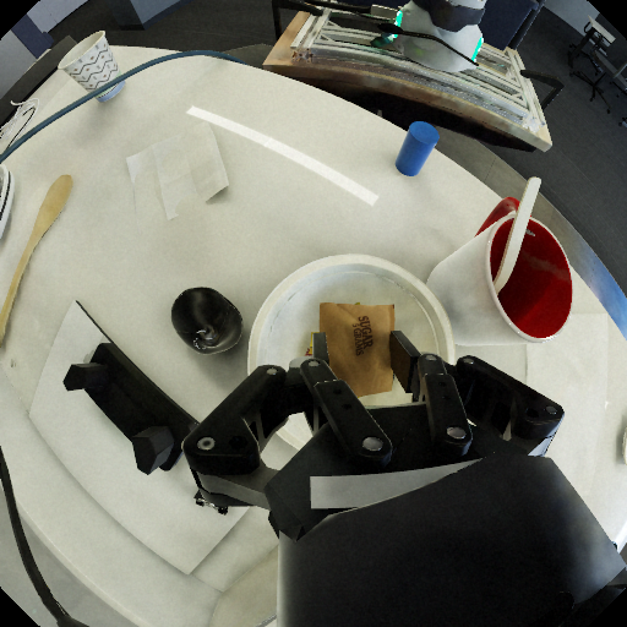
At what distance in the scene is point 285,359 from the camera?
0.241 meters

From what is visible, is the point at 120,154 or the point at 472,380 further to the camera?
the point at 120,154

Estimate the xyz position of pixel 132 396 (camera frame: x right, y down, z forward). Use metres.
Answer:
(-0.174, 0.079, 0.230)

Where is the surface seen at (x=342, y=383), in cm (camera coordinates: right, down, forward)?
(1.0, 2.5, 10.0)

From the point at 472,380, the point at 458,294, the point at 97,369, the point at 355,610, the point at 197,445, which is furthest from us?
the point at 97,369

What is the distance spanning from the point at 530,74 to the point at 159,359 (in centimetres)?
83.8

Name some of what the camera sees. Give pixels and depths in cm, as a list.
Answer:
- black stand (136, 401): 22.9 cm
- paper cup (94, 77): 23.7 cm
- wooden spoon (53, 206): 27.4 cm
- white utensil (524, 211): 14.4 cm
- blue cylinder (419, 146): 22.1 cm
- white paper napkin (206, 164): 26.4 cm

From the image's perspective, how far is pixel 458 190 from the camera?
271 mm

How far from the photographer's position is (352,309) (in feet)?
0.580

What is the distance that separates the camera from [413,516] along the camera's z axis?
0.034 meters

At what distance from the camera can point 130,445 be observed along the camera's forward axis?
0.236 meters

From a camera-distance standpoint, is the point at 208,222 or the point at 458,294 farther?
the point at 208,222

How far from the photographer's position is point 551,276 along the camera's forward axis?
17.0 cm

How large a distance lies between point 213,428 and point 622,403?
54.0 cm

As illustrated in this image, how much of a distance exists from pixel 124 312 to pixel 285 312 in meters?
0.183

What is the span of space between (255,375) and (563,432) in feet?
1.227

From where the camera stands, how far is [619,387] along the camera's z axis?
0.241 m

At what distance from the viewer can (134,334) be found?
0.255 meters
